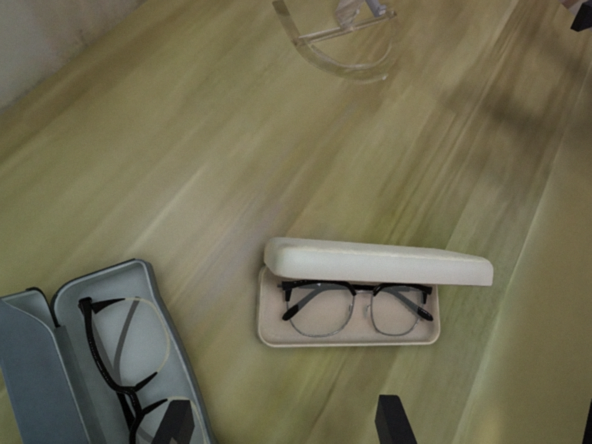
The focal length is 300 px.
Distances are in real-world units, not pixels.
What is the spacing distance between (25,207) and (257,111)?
19.3 cm

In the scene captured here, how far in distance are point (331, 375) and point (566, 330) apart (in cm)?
27.2

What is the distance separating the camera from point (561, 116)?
15.21 inches

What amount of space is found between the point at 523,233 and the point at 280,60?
1.050 feet

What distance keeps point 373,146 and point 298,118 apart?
81 millimetres

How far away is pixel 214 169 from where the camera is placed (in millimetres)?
253

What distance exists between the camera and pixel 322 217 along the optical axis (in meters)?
0.270

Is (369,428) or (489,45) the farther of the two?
(489,45)

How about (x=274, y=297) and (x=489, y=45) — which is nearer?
(x=274, y=297)

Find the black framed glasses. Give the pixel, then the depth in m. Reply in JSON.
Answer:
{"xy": [399, 305], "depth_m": 0.254}

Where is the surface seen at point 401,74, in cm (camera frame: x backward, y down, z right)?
(-32.9, -16.4, 11.8)

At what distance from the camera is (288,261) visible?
0.570 feet

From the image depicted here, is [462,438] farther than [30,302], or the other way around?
[462,438]

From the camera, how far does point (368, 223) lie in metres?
0.281

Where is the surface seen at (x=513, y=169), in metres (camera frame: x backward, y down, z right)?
(-0.345, -0.060, 0.253)

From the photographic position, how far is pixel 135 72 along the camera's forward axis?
25.2 cm

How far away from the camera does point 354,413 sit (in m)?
0.243

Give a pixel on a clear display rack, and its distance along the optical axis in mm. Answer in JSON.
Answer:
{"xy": [351, 72], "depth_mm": 304}

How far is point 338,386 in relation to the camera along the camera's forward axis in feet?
0.798
